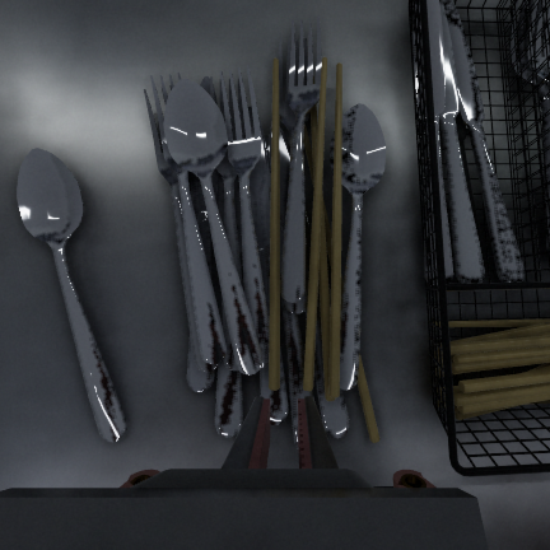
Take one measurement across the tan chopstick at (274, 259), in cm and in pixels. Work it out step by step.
Physical size ~ 22.0 cm
Opposite edges: (274, 58), (274, 390)
Size in the image = 390 - 58 = 332 px
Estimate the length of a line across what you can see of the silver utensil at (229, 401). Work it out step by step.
Physical size ~ 4.2 cm
Opposite edges: (229, 369), (229, 437)
Size in the image = 437 - 369 = 68 px
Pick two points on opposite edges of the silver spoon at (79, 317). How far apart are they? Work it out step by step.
Physical size ~ 19.4 cm
Opposite edges: (36, 147), (110, 441)
Size in the image = sqrt((110 - 36)**2 + (441 - 147)**2) = 303 px
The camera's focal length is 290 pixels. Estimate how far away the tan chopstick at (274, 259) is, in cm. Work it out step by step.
Depth = focal length * physical size / size in the image = 290 * 22.0 / 332 = 19.2 cm
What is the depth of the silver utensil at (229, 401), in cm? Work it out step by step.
Depth = focal length * physical size / size in the image = 290 * 4.2 / 68 = 17.9 cm
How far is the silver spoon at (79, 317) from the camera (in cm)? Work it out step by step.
Depth = focal length * physical size / size in the image = 290 * 19.4 / 303 = 18.6 cm
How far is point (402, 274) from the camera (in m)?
0.205
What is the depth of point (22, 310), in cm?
19.1
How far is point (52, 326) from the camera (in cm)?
19.1
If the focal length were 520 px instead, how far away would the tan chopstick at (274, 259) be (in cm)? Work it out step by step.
Depth = focal length * physical size / size in the image = 520 * 22.0 / 332 = 34.5 cm
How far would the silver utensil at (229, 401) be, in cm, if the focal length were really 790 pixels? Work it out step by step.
Depth = focal length * physical size / size in the image = 790 * 4.2 / 68 = 48.8 cm
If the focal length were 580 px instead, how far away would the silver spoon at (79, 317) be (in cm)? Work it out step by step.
Depth = focal length * physical size / size in the image = 580 * 19.4 / 303 = 37.1 cm
